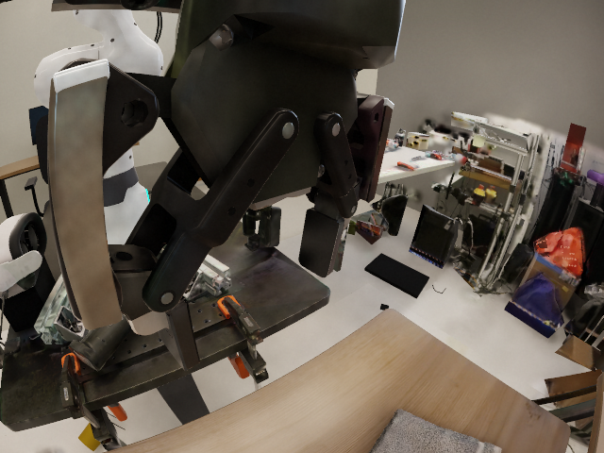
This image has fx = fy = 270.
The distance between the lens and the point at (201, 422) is 0.3 metres.
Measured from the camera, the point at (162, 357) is 0.3 metres away.
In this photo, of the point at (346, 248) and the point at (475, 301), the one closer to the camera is the point at (475, 301).
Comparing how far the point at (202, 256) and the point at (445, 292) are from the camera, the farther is the point at (445, 292).
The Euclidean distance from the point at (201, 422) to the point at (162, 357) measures 0.1 metres.
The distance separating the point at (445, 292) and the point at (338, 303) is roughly 0.8 metres.
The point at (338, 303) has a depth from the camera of 1.5 metres.
